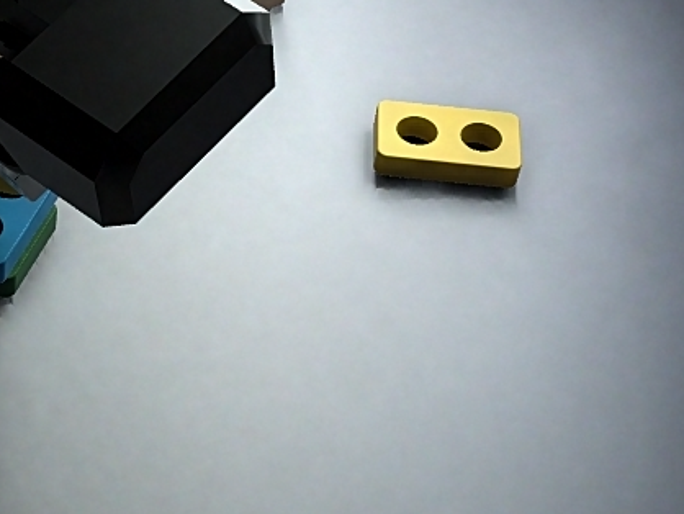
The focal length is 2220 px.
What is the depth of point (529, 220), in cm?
67.9
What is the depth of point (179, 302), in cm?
65.1
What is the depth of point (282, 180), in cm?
68.5
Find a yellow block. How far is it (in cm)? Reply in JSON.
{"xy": [506, 141], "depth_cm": 68.7}
